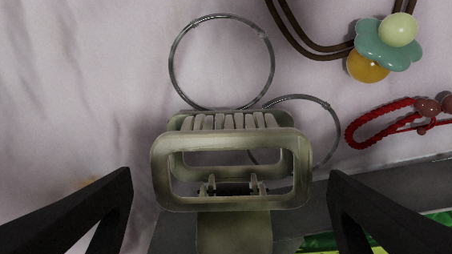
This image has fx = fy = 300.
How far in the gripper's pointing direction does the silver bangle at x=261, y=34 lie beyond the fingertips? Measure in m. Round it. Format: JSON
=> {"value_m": 0.03}
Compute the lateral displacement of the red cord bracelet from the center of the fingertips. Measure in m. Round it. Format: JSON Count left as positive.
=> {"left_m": -0.08}
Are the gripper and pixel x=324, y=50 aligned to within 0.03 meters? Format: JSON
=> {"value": false}
